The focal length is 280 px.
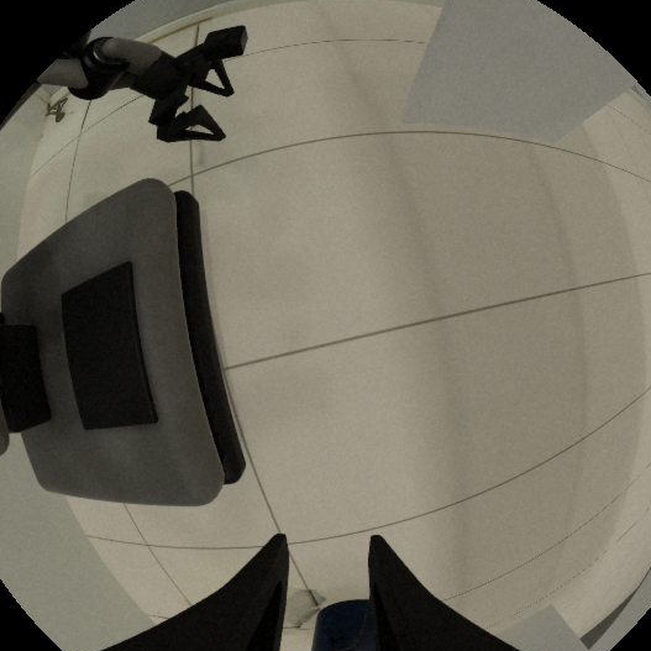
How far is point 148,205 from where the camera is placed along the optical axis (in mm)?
293

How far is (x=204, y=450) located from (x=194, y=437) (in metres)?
0.023

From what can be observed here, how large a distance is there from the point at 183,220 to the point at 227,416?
1.020 ft

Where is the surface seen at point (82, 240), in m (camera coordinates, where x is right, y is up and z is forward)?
(-0.349, 0.132, 0.283)

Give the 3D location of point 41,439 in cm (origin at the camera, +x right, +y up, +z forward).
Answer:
(-50.4, -17.8, 27.7)

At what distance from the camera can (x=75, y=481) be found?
0.276m

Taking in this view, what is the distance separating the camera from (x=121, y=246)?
11.14 inches

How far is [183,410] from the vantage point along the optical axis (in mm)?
296

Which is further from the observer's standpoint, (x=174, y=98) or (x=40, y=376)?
(x=40, y=376)

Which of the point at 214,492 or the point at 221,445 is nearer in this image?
the point at 214,492

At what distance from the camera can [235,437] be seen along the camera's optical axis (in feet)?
1.312

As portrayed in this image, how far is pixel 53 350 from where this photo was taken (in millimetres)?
280

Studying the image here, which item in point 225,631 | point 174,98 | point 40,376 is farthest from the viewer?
point 40,376

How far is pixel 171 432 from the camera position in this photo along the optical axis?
282 mm

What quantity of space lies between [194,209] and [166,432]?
0.338 meters

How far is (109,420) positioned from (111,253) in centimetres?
21.5

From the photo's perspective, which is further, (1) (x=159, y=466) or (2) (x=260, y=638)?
(1) (x=159, y=466)

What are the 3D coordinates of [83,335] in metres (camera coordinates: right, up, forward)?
(-0.322, -0.004, 0.274)

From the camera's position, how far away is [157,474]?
278 millimetres

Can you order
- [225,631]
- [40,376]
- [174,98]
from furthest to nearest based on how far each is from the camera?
[40,376] > [174,98] > [225,631]

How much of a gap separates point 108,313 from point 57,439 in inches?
10.10

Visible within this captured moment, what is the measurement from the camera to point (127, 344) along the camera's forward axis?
0.274m

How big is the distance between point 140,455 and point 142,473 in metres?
0.029
